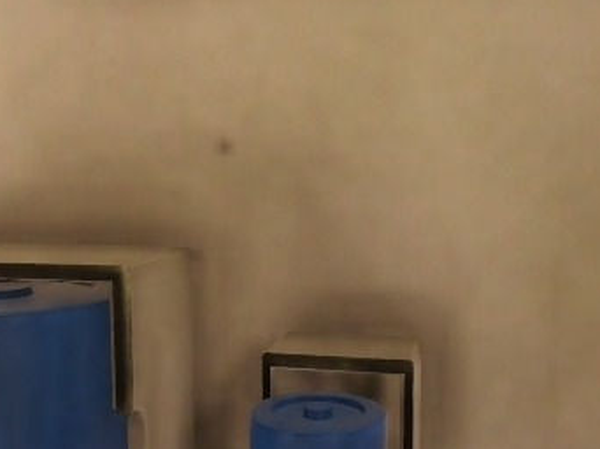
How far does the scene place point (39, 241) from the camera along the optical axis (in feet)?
0.374

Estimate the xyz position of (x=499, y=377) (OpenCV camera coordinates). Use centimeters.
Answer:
(2.6, 2.0, 10.1)

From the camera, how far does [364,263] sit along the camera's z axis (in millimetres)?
104

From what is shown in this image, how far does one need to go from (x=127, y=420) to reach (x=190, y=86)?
0.045 meters

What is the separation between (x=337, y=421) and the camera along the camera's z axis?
80mm

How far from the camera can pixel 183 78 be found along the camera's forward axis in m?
0.107

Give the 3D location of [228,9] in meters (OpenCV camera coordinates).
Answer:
(-0.009, -0.028, 0.105)

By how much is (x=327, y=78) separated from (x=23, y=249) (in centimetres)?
4.7

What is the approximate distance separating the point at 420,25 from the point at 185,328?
50 mm

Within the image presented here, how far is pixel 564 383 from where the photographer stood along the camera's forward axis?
0.326 ft

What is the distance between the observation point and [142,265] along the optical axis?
0.093 metres

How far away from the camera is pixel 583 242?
3.85 inches

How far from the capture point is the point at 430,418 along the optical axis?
4.07 inches

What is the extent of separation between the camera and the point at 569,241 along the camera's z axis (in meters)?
0.098

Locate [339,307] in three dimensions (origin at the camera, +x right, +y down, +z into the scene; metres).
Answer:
(0.005, 0.011, 0.105)

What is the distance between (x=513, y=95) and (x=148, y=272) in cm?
5.0
